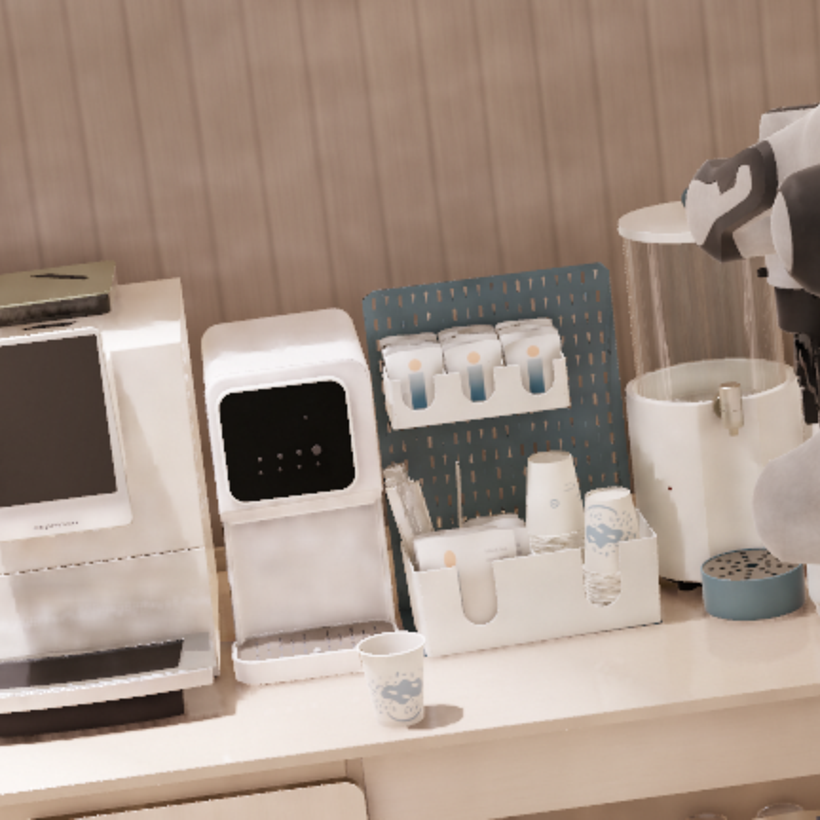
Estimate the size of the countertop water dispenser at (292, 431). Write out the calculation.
Physical span ≈ 37.7 cm
Endpoints: (277, 315), (318, 625)
Apparent span = √((318 - 277)² + (625 - 315)²) = 313 px
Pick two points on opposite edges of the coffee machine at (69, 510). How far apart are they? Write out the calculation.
Physical span ≈ 41.0 cm
Endpoints: (43, 301), (86, 647)
Apparent span = √((86 - 43)² + (647 - 301)²) = 349 px
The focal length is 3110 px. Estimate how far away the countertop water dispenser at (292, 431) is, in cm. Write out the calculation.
Depth = focal length · physical span / apparent span = 3110 · 37.7 / 313 = 374.6 cm
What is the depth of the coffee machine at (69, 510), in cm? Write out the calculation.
Depth = focal length · physical span / apparent span = 3110 · 41.0 / 349 = 365.4 cm
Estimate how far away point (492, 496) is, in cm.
368.7
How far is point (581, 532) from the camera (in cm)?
360.1
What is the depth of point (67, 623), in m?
3.508
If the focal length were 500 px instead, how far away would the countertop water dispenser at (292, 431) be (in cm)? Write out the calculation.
Depth = focal length · physical span / apparent span = 500 · 37.7 / 313 = 60.2 cm
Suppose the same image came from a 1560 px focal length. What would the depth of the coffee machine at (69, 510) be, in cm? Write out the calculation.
Depth = focal length · physical span / apparent span = 1560 · 41.0 / 349 = 183.3 cm
